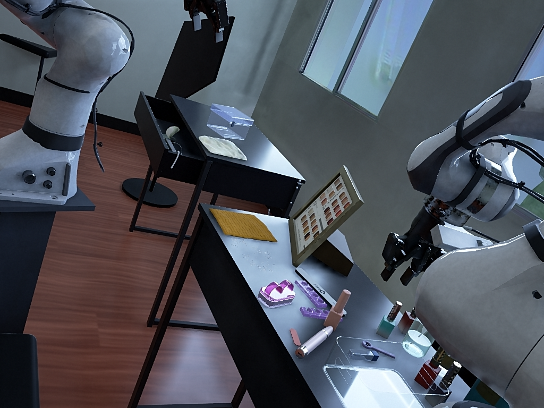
| the nail colour chart located at (326, 205) depth | 1.36 metres |
| the pale towel located at (226, 146) depth estimate | 1.92 metres |
| the clear box located at (226, 125) distance from lens | 2.05 metres |
| the point at (233, 140) behind the pink nail brush located at (279, 291) (depth) | 1.02 metres |
| the point at (183, 355) depth | 1.96 metres |
| the point at (236, 171) depth from viewpoint | 1.85 metres |
| the point at (113, 214) / the pink nail brush located at (279, 291) distance | 1.90 metres |
